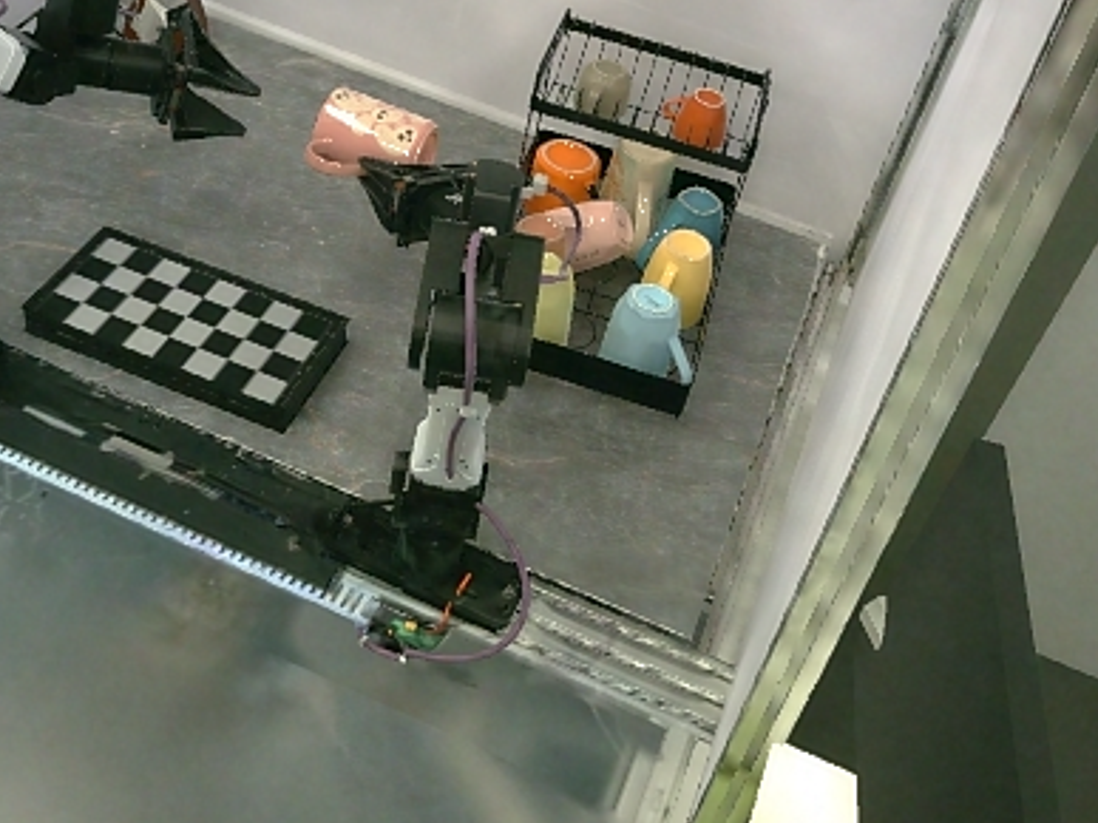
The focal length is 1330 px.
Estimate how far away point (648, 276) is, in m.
1.587
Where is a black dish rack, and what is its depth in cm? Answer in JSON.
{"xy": [557, 367], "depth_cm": 149.9}
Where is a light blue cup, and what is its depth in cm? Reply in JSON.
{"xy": [639, 316], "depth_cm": 145.1}
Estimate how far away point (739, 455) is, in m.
1.506
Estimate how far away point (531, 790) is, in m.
1.159
